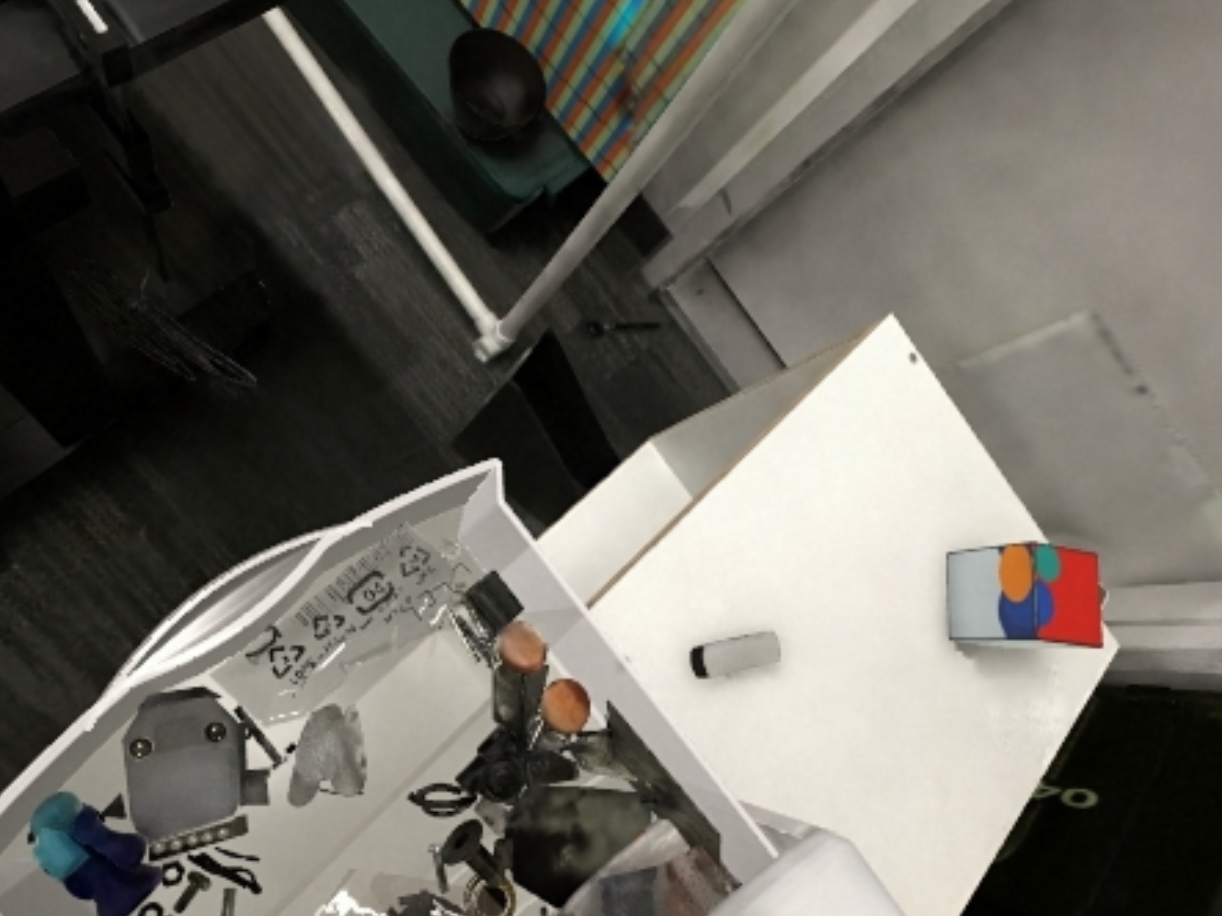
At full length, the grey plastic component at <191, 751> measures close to 4 cm.
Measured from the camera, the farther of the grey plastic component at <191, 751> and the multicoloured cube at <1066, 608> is the multicoloured cube.
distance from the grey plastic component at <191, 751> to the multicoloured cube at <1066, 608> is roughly 46 cm
